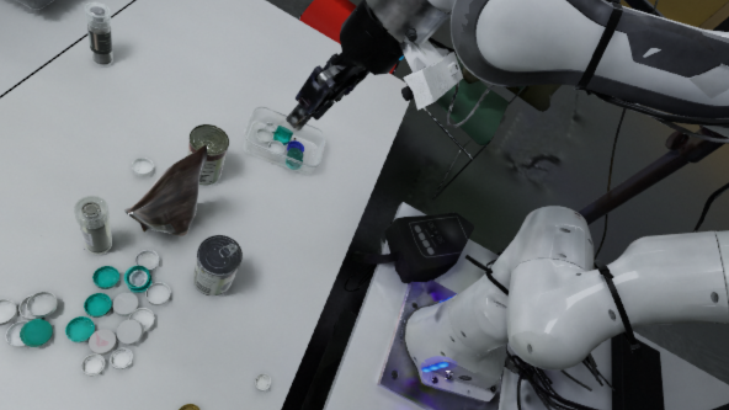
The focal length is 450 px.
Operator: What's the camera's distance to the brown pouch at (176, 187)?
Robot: About 74 centimetres.
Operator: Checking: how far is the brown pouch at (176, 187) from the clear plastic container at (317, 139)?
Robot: About 43 centimetres.
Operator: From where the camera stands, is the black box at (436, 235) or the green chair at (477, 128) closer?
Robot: The black box.
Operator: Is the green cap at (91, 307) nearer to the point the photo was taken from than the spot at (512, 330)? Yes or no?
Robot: No.
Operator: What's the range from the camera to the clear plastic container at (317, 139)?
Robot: About 111 centimetres.
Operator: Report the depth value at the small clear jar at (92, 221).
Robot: About 68 centimetres.
